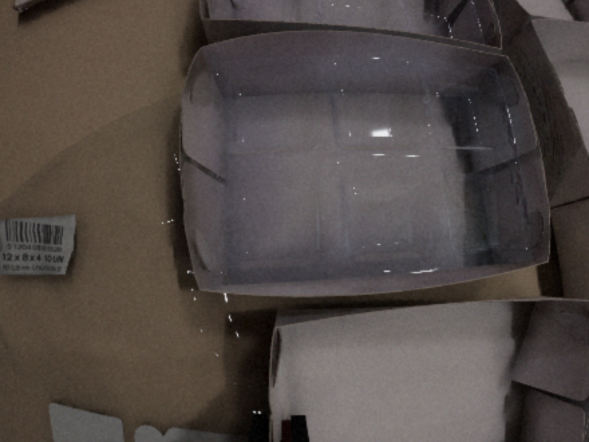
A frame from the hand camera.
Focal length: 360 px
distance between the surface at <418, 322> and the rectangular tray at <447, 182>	6 centimeters
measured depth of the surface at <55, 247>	13 centimeters
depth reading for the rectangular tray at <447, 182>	13 centimeters
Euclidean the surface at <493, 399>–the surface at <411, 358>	5 centimeters
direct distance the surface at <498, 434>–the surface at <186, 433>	14 centimeters
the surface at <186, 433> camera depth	13 centimeters
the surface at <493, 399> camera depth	13 centimeters
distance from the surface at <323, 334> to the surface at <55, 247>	12 centimeters
